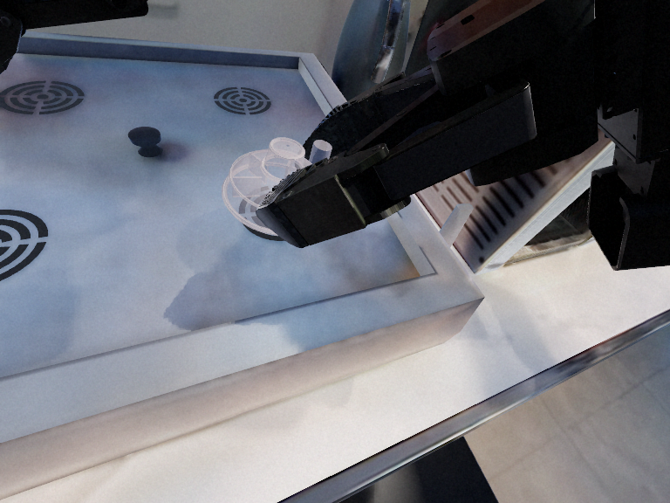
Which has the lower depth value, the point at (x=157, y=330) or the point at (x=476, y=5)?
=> The point at (x=476, y=5).
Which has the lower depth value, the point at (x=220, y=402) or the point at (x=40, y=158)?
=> The point at (x=220, y=402).
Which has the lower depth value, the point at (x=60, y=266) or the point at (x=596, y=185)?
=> The point at (x=596, y=185).
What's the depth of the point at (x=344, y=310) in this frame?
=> 0.198 metres.
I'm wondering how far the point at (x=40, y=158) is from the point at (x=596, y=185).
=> 0.431 metres.
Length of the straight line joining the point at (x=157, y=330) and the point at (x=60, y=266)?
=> 0.087 metres.
